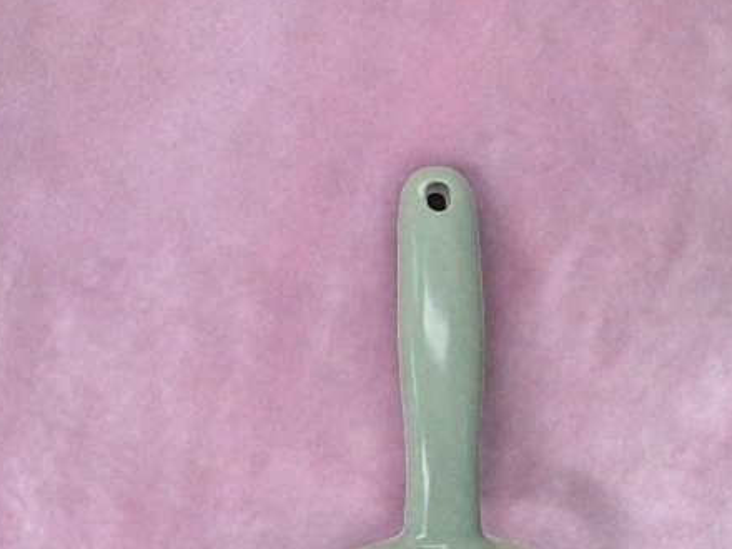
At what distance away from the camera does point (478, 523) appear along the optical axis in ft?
0.549

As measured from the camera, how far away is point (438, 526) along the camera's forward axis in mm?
165

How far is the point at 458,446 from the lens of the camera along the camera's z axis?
0.164 m

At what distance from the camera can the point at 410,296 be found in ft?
0.580

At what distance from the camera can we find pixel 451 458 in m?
0.164

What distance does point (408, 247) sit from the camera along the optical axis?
182mm

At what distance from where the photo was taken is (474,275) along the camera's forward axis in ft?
0.585

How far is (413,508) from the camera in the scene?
0.167 m
